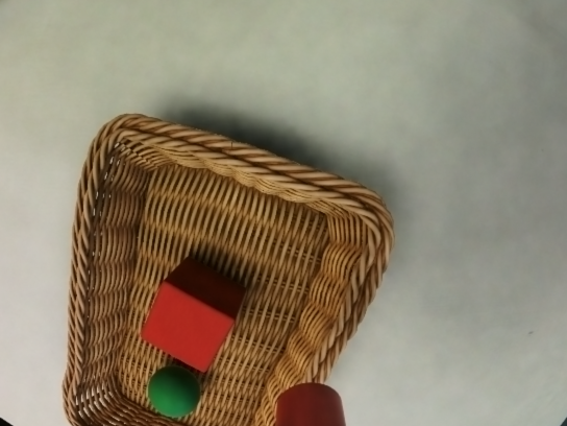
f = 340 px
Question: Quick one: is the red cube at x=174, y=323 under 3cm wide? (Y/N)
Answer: N.

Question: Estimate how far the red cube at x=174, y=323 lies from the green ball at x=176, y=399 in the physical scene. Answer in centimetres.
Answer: 7.6cm.

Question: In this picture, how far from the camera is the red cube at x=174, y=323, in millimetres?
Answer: 198mm.

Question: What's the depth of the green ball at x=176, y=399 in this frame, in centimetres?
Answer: 22.5cm.

